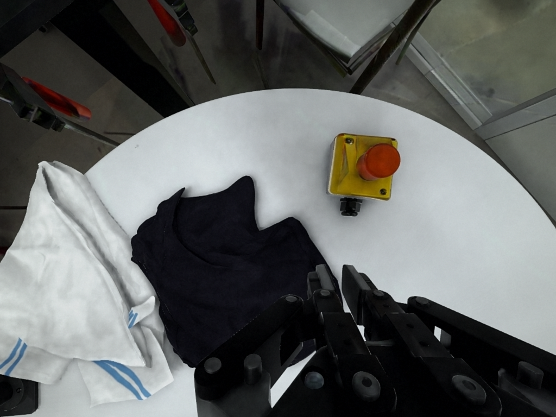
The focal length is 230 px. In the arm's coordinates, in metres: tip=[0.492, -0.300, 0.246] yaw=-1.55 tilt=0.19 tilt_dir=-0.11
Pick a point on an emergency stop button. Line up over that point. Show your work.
Emergency stop button: at (349, 165)
Where the gripper would land: (306, 248)
Error right in the picture ≈ 0.047 m
Error up in the picture ≈ 0.105 m
Picture right, in the arm's axes = (cos(yaw), sin(yaw)) = (cos(-1.55), sin(-1.55)) = (0.021, -1.000)
Picture up, in the arm's axes = (-sin(yaw), cos(yaw)) = (1.000, 0.021)
Move = error right × picture right + error up × picture up = 0.047 × (0.021, -1.000) + 0.105 × (1.000, 0.021) = (0.106, -0.045) m
New position = tip + move = (0.492, -0.300) + (0.106, -0.045) = (0.598, -0.345) m
Distance to move = √(0.106² + (-0.045)²) = 0.115 m
Lined up before moving (within 0.02 m)? 0.115 ≥ 0.02, so no
